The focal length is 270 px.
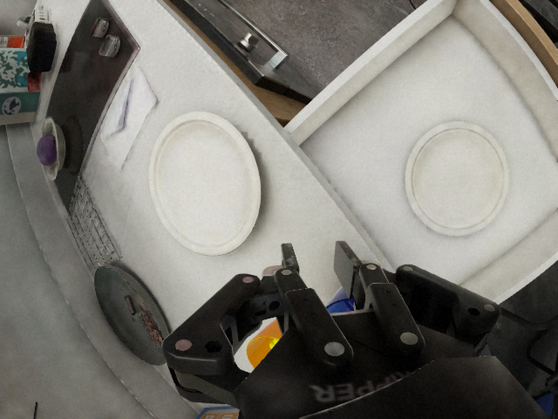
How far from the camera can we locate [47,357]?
37.4 centimetres

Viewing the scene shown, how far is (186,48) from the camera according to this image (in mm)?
300

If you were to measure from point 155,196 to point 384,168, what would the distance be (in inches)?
13.62

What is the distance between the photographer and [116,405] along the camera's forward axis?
1.400 ft

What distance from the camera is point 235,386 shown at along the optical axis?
0.224 feet

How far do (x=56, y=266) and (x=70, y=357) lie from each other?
23.6 cm

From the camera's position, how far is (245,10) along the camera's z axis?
1.094 m

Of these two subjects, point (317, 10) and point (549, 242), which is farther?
point (317, 10)

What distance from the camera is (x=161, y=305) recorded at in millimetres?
455

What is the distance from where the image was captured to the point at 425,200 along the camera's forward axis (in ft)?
1.226

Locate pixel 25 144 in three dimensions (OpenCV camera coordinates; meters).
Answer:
(-0.841, -0.216, 0.576)

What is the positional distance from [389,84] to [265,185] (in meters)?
0.255

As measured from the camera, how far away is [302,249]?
30.4cm

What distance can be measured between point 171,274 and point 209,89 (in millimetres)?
299

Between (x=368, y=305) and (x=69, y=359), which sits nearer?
(x=368, y=305)

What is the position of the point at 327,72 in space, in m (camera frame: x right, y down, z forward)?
(0.211, -0.594, 1.038)
